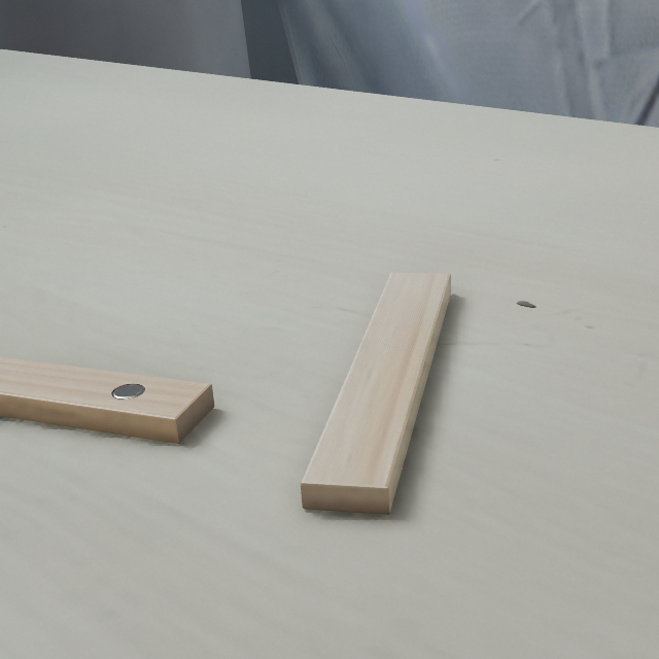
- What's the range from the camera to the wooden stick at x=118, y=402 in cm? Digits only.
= 23
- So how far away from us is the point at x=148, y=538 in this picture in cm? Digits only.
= 20
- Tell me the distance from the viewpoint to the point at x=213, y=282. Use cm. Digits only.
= 31
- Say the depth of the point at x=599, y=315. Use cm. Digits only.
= 27
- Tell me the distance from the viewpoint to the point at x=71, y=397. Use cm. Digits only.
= 23
